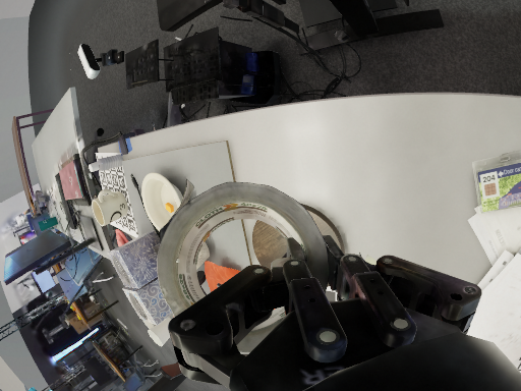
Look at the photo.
Please find the distance between the paper sheets @ [494, 227] and the gripper's fingertips. In centimeters, please.
Answer: about 29.9cm
